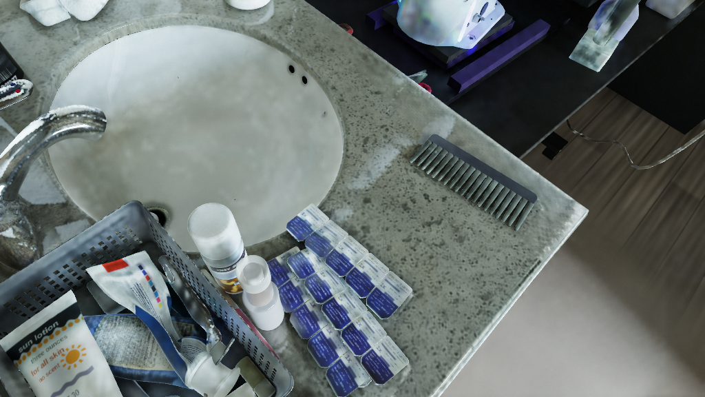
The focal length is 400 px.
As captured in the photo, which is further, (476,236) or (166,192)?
(166,192)

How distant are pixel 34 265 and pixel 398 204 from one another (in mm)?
353

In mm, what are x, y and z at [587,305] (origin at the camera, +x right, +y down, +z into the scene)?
(758, 345, 1296)

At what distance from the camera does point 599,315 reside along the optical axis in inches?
50.49

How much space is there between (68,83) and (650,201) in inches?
72.01

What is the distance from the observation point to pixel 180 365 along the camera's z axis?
320mm

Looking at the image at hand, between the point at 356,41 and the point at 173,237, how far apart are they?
0.40m

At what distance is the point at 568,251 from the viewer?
1.39m

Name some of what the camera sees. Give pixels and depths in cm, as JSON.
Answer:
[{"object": "wide toothed comb", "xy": [515, 189], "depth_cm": 49.0}]

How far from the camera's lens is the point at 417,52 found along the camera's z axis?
76.7 centimetres

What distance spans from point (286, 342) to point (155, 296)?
0.13 m

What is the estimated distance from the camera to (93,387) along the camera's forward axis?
304 mm

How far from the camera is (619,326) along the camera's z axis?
4.163ft

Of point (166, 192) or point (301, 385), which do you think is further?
point (166, 192)

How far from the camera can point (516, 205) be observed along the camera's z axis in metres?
0.48

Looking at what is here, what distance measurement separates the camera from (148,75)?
646mm

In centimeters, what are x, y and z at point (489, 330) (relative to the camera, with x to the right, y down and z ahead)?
(13.8, 13.3, 40.4)

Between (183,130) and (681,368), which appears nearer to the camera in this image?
(183,130)
